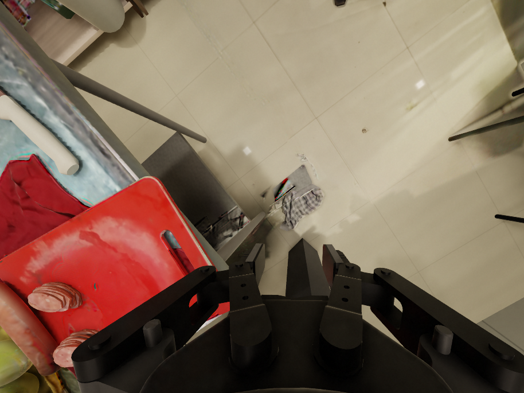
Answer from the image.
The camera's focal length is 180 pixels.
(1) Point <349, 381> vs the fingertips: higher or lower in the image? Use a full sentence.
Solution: In the image, point <349, 381> appears lower than the fingertips.
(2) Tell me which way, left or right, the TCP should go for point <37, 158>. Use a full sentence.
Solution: To bring the tool in line with point <37, 158>, nudge it left.
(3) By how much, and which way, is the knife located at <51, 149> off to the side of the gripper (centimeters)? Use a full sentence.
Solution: In the left-right direction, the knife located at <51, 149> is displaced from the claw by 36.1 centimetres left.
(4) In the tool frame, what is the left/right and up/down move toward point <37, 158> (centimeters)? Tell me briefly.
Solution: Go 41.0 centimetres left and 9.8 centimetres up.
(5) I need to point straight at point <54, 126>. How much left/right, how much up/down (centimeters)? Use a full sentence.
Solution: Along its own axes, the gripper should go toward point <54, 126> by 37.4 centimetres left and 14.6 centimetres up.
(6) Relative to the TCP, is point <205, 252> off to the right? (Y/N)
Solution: N.
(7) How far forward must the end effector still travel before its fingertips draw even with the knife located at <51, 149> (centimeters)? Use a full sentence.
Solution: Counting only the direction the gripper points, the knife located at <51, 149> is ahead of the jaw tips by 13.0 centimetres.
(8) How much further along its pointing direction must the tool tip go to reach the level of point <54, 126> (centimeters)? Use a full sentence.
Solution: The axial distance from the jaws to point <54, 126> is 15.0 centimetres.
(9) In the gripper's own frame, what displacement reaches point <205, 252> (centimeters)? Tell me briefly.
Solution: You'd move 14.6 centimetres left, 5.6 centimetres down and 13.7 centimetres forward.
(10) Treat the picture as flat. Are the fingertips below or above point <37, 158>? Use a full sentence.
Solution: The fingertips appear below point <37, 158> in the picture.
